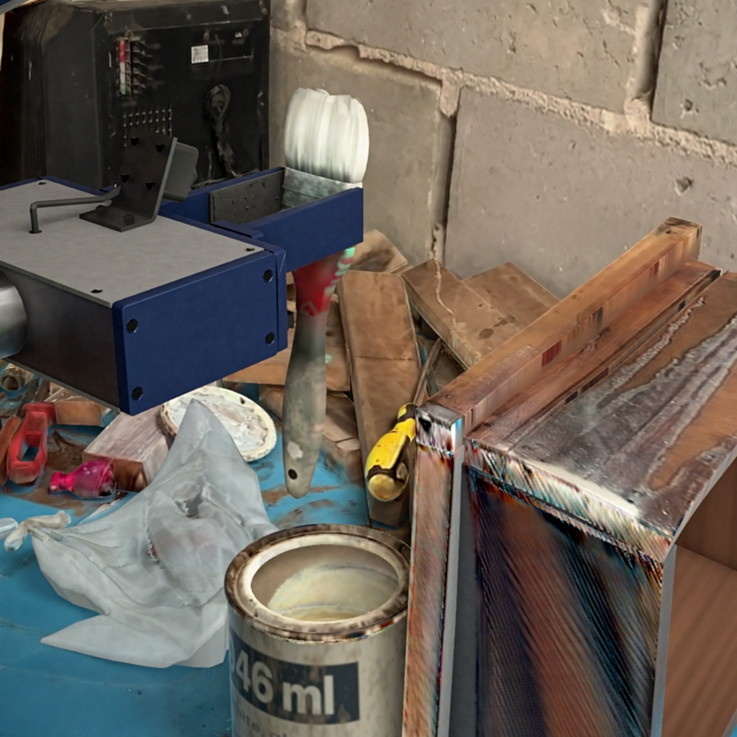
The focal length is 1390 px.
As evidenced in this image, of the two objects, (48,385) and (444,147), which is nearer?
(48,385)

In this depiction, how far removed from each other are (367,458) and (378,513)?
0.050 metres

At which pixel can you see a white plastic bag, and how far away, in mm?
(132, 586), 905 mm

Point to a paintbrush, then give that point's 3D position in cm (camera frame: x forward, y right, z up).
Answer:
[314, 278], at (67.8, -2.6, 4.4)

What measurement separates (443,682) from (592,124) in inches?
24.05

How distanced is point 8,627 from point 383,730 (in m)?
0.286

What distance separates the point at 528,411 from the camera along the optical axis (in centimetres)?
65.4

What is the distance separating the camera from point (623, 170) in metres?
1.144

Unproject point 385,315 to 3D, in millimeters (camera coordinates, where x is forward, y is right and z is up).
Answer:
(1176, 14, 45)

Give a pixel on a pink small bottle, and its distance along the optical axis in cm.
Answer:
[104, 484], 102.8 cm

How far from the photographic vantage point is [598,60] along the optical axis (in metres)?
1.135

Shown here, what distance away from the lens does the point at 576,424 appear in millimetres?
650

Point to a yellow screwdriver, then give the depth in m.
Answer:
(394, 473), 0.967 m

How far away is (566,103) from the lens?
1.168 m

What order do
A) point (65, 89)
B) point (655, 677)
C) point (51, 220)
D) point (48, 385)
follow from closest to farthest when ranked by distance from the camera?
1. point (51, 220)
2. point (655, 677)
3. point (48, 385)
4. point (65, 89)

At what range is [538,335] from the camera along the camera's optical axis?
0.704m

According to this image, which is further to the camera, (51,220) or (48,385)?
(48,385)

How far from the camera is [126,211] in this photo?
584 mm

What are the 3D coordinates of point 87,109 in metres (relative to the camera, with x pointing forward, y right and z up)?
(1.271, -0.256, 0.237)

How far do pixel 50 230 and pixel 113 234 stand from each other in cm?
2.7

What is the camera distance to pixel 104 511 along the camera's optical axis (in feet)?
3.360
